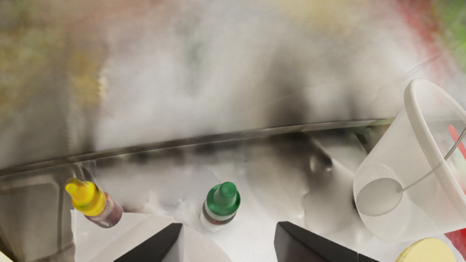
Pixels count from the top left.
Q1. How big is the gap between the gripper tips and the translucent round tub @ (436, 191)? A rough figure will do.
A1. 12 cm.

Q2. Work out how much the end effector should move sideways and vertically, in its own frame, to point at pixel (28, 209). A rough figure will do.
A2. Left by 18 cm, down by 4 cm.

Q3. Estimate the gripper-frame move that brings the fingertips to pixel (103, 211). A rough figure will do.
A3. Left by 8 cm, down by 2 cm, forward by 6 cm.

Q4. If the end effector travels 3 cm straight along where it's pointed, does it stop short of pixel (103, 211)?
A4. Yep.

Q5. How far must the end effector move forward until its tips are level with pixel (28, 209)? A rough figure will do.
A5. 8 cm.

